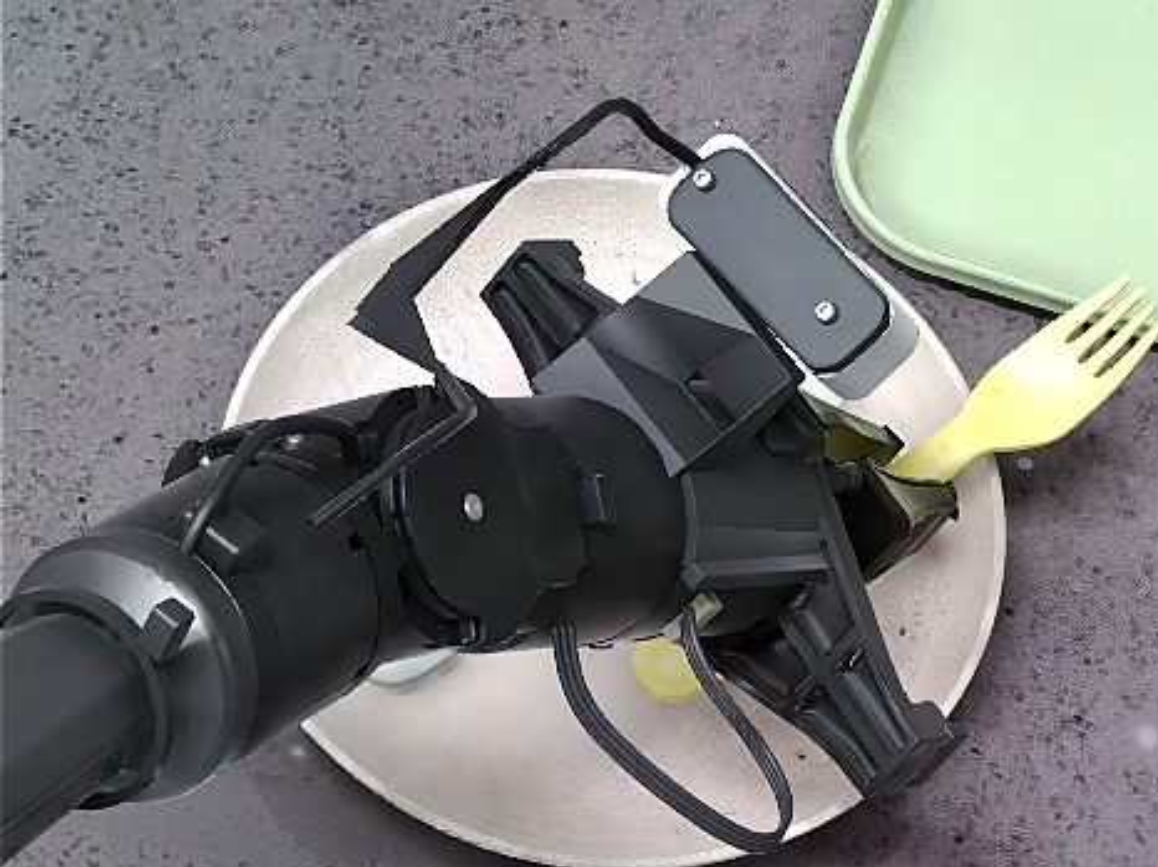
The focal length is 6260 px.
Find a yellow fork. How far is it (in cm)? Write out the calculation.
Position in the image: (1049, 406)
Edges: (1000, 360), (1063, 434)
Span in pixels = sqrt((1063 - 1000)^2 + (434 - 360)^2) = 97 px
True span ≈ 2.5 cm
Depth = focal length * true span / span in pixels = 6260 * 2.5 / 97 = 161.3 cm
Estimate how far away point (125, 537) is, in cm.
125.9
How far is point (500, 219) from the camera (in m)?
1.59
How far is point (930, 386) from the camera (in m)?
1.58
